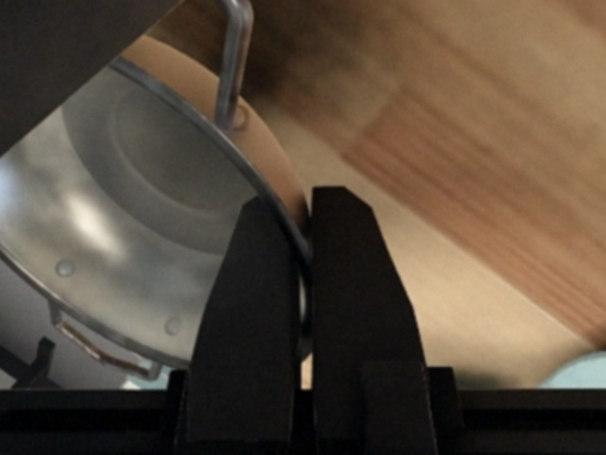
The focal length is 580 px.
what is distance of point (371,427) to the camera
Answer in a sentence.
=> From the viewpoint of this photo, point (371,427) is 0.080 m away.
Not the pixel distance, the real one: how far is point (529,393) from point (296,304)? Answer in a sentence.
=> distance from point (529,393) to point (296,304) is roughly 0.039 m
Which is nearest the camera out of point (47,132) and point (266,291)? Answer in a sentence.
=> For point (47,132) versus point (266,291), closer to the camera is point (266,291).
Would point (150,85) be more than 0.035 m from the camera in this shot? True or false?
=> True
